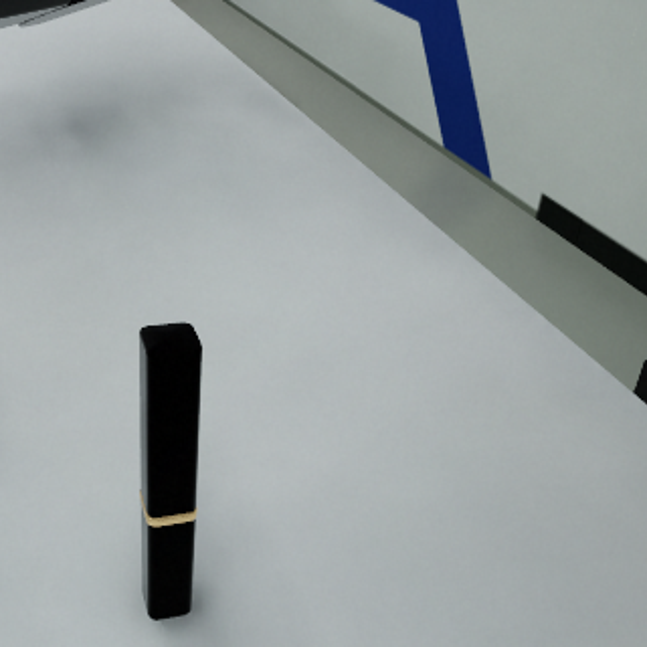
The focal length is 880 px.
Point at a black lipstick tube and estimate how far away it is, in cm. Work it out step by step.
Location: (162, 385)
Endpoints: (139, 419), (199, 419)
Size in the image = 199 - 139 = 60 px
Physical size: about 1.6 cm
Depth = focal length * physical size / size in the image = 880 * 1.6 / 60 = 23.5 cm
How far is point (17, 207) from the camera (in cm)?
52.1
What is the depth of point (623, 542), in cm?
30.6
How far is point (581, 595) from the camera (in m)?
0.285
